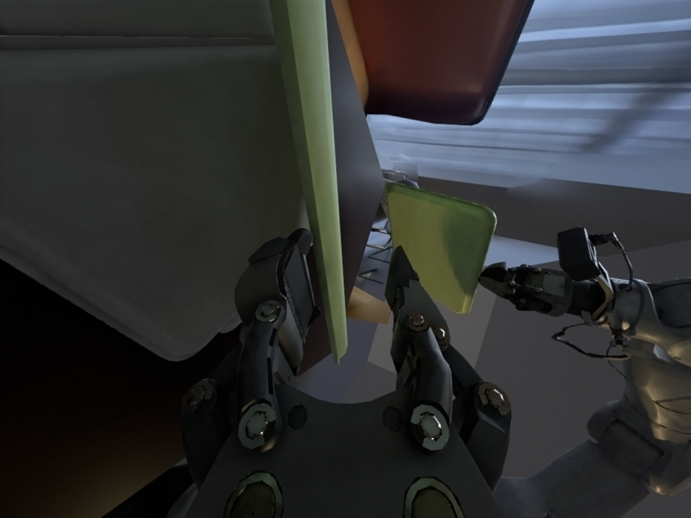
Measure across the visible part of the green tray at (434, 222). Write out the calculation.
Real size ≈ 20.3 cm
Opposite edges: (391, 235), (484, 263)
Apparent size = √((484 - 391)² + (263 - 235)²) = 97 px
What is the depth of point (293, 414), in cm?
5.9
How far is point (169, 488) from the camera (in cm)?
48.6
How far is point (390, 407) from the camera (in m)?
0.060
